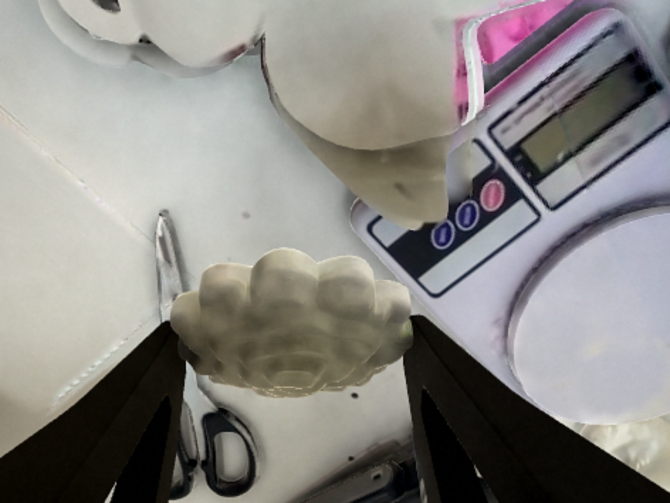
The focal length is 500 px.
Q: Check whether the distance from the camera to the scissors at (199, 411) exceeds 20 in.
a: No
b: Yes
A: a
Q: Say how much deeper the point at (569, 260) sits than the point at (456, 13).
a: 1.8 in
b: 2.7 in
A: b
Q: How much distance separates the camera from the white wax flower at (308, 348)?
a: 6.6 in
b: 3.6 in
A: b
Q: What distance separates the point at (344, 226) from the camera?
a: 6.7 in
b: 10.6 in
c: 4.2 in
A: b
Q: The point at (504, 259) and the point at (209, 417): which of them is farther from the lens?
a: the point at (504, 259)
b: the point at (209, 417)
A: b
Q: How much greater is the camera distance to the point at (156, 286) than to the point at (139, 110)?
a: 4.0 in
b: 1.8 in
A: b
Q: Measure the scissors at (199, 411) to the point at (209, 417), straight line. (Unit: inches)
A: 0.3 in.
